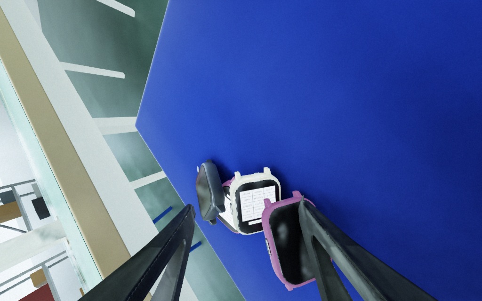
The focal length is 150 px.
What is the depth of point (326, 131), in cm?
9.8
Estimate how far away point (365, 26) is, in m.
0.078
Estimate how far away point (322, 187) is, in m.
0.108
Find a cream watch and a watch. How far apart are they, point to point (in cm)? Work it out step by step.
Cream watch: at (247, 191), depth ~ 10.8 cm
Watch: at (213, 203), depth ~ 12.4 cm
Gap across the image ~ 3.2 cm
Depth gap = 12.4 - 10.8 = 1.6 cm
Distance = sqrt(gap across the image**2 + depth gap**2) = sqrt(3.2**2 + 1.6**2) = 3.6 cm
